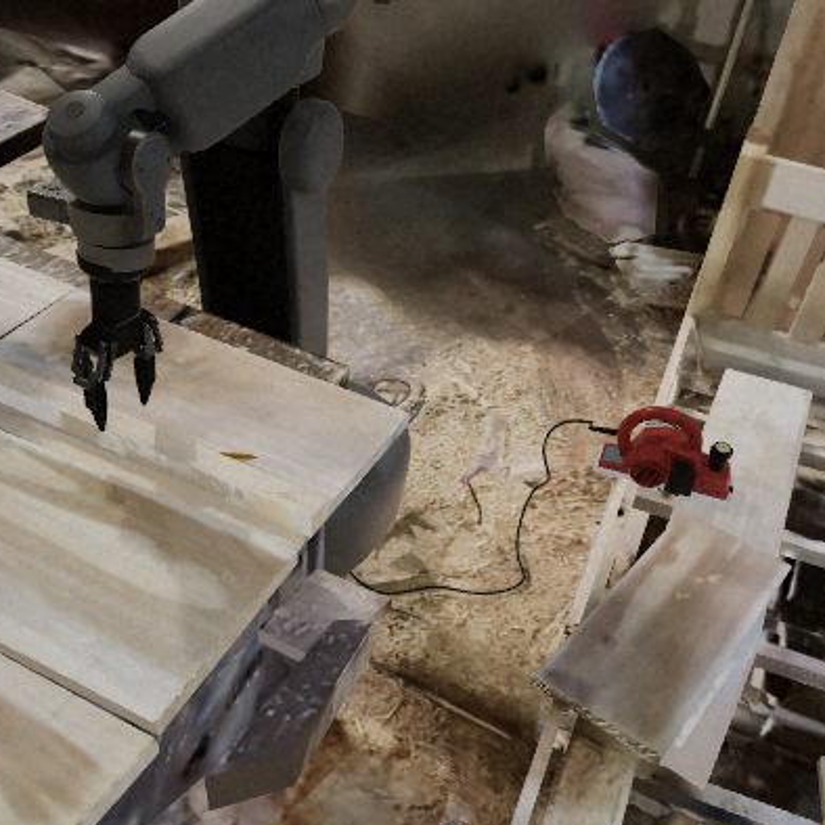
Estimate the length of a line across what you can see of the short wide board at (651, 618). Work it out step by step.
Actual span ≈ 22.4 cm
Endpoints: (610, 590), (723, 667)
Span in the image = sqrt((723 - 610)^2 + (667 - 590)^2) = 137 px
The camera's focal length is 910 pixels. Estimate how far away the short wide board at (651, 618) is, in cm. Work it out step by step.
Distance from the camera = focal length * actual span / span in the image = 910 * 22.4 / 137 = 148.8 cm
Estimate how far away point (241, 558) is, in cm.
92.8
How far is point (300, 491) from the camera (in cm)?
99.1
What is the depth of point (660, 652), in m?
1.473
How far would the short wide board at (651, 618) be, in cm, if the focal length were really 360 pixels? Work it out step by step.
Distance from the camera = focal length * actual span / span in the image = 360 * 22.4 / 137 = 58.9 cm
